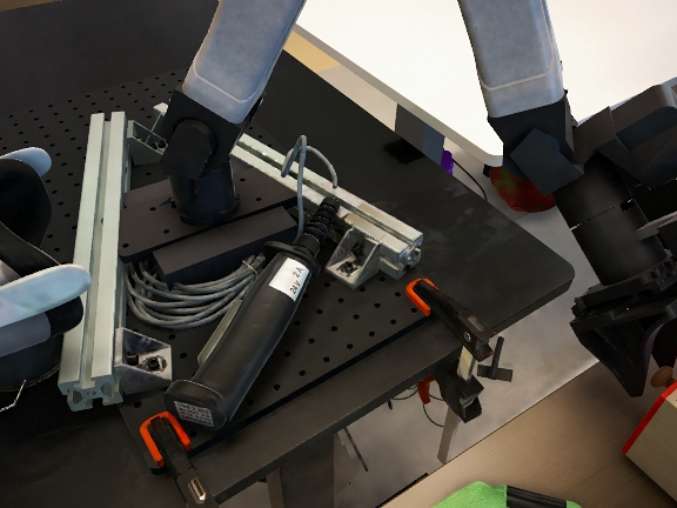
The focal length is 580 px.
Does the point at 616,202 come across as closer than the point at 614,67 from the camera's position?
Yes

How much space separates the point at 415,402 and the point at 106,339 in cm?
96.8

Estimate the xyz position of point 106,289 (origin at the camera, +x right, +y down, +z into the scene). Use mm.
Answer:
(-205, 32, 525)

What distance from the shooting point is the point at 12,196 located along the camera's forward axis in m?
0.52

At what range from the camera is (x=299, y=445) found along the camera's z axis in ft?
1.55

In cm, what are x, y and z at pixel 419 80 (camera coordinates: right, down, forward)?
(13.4, -28.7, 95.8)

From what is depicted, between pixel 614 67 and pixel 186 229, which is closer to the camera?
pixel 186 229

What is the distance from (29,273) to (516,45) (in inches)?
14.57

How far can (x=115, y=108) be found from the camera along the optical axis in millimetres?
825

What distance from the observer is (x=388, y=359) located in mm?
533

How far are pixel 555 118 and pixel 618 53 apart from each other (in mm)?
766

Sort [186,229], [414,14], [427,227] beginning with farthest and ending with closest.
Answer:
[414,14] → [427,227] → [186,229]

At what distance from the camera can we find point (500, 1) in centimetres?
38.4

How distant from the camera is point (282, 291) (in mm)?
511

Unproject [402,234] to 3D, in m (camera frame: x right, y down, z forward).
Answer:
(0.064, -0.019, 0.581)

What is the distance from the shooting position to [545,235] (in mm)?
1750

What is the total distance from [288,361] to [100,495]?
17.5 centimetres

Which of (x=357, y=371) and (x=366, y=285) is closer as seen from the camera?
(x=357, y=371)

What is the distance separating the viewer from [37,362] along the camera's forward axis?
506 mm

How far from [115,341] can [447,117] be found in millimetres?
595

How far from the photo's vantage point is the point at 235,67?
1.530 ft

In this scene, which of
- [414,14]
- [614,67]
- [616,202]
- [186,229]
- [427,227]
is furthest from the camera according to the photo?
[414,14]

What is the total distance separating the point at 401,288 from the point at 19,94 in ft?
2.17
